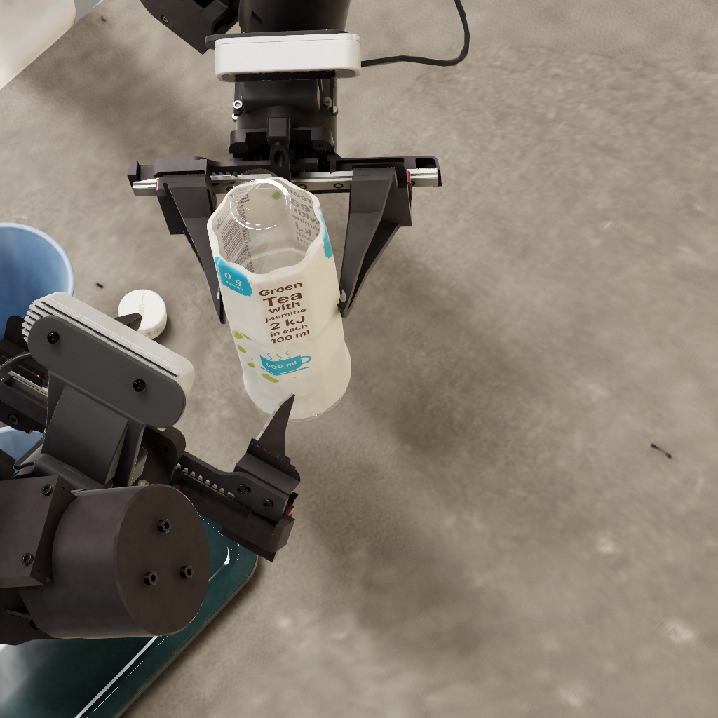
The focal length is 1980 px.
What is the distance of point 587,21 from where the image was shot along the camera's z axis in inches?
54.70

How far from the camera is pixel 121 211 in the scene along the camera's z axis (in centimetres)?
129.0

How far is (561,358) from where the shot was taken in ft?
4.134

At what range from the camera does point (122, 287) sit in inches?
49.75

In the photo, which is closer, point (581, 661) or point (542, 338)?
point (581, 661)

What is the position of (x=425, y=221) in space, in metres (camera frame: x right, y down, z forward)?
(0.044, -0.090, 1.302)

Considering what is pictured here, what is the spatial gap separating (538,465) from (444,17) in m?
0.348

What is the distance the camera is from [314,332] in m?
1.052

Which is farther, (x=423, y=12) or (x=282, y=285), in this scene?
(x=423, y=12)

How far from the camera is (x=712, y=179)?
1333 millimetres

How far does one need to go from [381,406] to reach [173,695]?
22.6 centimetres

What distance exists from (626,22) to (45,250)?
1.542 feet

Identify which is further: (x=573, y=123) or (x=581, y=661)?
(x=573, y=123)

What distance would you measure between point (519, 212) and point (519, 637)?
298 millimetres

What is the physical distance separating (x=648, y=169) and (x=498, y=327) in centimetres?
16.5

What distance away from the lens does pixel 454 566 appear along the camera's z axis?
1188mm

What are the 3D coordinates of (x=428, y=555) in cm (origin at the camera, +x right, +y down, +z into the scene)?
(4.2, 11.8, 119.0)

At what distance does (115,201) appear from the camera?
1.294 metres

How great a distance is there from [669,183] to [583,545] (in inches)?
10.83

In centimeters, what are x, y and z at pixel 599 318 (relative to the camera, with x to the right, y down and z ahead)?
(15.5, -2.6, 127.6)

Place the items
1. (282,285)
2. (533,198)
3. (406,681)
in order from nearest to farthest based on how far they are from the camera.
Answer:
(282,285)
(406,681)
(533,198)

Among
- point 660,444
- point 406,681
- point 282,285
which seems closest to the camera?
point 282,285

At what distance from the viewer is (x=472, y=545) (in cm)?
119.5
